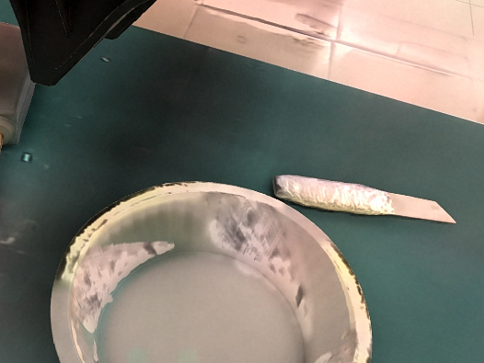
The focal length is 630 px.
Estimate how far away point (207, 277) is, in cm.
32.1
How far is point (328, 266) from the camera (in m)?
0.299
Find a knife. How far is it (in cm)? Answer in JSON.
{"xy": [331, 200], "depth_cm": 36.3}
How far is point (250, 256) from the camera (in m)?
0.327
